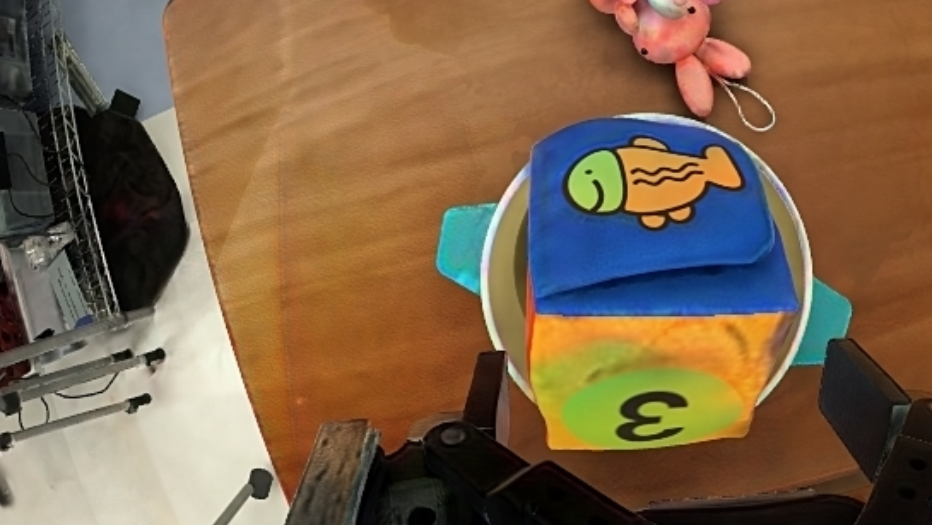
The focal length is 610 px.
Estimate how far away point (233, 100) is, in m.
0.282
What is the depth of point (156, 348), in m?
1.167
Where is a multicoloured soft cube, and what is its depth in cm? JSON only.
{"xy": [635, 219], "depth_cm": 16.7}
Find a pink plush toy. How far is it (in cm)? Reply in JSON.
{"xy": [642, 2], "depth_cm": 23.2}
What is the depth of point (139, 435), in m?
1.218
